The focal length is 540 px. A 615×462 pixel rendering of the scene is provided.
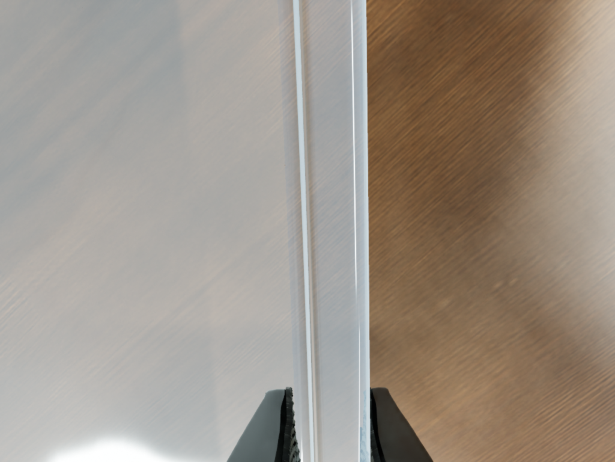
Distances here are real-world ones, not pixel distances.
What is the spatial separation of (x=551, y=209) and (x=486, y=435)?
0.317 ft

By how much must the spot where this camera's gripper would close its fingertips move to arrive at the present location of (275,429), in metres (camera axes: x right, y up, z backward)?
(-0.008, 0.001, 0.016)

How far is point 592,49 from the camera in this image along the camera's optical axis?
0.611 feet

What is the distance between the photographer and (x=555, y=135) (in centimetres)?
19.3

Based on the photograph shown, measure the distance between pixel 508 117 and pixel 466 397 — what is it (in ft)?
0.367

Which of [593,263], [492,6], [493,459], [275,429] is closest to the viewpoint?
[275,429]

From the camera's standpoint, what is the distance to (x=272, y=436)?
0.075 metres

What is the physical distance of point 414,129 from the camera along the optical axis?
19.4 cm

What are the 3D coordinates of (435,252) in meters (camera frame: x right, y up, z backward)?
(0.049, -0.008, -0.204)

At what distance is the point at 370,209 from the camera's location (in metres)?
0.201

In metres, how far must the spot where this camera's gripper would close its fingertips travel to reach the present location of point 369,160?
0.119

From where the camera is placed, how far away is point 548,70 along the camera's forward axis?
0.188 meters

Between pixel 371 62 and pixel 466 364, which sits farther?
pixel 466 364

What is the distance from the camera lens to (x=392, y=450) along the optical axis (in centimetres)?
7.1

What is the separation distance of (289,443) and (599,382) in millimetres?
191

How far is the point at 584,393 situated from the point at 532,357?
2.8cm

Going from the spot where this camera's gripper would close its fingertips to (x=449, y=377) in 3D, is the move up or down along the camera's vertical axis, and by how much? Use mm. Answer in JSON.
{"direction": "down", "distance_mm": 29}

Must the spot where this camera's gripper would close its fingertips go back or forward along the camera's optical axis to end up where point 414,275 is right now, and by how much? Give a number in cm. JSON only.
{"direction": "forward", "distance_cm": 11.4}

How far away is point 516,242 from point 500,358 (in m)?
0.048

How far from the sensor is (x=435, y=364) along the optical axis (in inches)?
8.48

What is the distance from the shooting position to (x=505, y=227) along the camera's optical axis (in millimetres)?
202

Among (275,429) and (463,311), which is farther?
(463,311)

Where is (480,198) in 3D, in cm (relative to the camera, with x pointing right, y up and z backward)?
(6.4, 1.2, -19.9)

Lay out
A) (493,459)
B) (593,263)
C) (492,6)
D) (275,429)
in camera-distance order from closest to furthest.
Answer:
(275,429) < (492,6) < (593,263) < (493,459)

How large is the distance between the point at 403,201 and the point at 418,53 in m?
0.052

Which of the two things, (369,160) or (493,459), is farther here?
(493,459)

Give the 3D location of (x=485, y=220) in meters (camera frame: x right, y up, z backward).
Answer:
(0.067, 0.004, -0.201)
